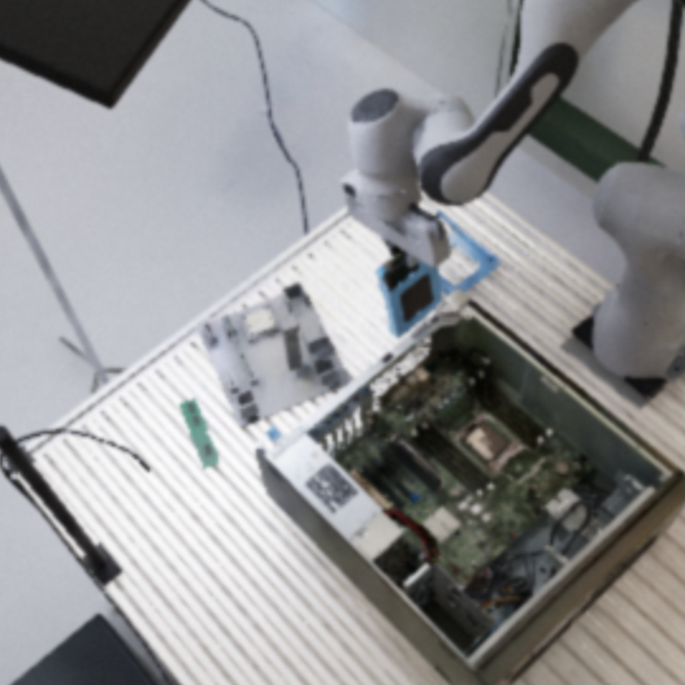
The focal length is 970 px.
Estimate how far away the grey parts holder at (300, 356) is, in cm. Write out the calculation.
Real size ≈ 20.7 cm
Opposite edges: (218, 378), (326, 331)
Size in the image = sqrt((326 - 218)^2 + (378 - 331)^2) = 118 px
Distance = focal length * real size / size in the image = 970 * 20.7 / 118 = 170.2 cm
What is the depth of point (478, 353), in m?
1.614
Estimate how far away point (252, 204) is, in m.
2.941
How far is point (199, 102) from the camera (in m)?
3.166
